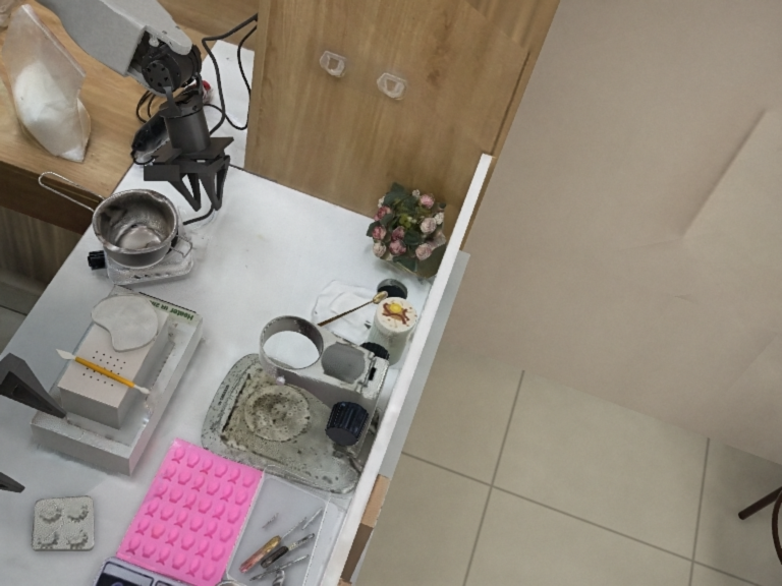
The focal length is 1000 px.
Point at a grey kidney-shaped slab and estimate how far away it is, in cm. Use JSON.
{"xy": [130, 333], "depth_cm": 137.5}
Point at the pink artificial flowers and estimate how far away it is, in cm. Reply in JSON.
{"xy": [406, 248], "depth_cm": 166.7}
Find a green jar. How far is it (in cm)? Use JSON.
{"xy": [394, 321], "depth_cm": 152.1}
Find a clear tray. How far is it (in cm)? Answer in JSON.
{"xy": [279, 499], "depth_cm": 143.1}
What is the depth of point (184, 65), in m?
1.356
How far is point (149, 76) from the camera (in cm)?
135.3
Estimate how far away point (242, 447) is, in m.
1.450
